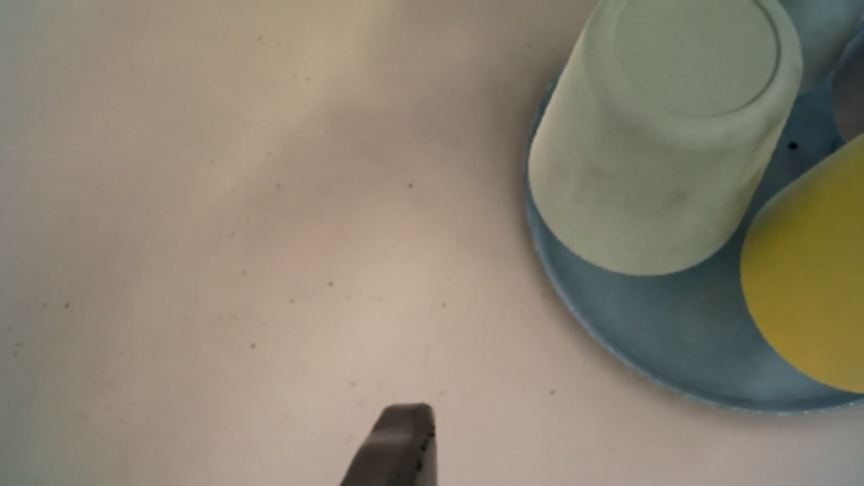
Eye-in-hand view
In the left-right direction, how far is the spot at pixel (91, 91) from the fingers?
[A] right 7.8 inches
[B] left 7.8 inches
[B]
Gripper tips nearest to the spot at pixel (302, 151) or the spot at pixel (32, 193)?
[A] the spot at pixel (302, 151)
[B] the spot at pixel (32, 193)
[A]
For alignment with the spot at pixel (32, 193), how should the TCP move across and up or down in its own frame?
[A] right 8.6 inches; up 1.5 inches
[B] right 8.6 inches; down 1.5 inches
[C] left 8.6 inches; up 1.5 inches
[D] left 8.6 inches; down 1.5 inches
[D]
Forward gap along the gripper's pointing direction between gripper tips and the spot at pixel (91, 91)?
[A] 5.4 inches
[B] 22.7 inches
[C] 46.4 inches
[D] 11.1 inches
[D]
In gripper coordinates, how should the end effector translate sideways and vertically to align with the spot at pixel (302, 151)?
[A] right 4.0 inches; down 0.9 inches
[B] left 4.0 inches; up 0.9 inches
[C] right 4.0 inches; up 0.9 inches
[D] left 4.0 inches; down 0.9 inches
[D]
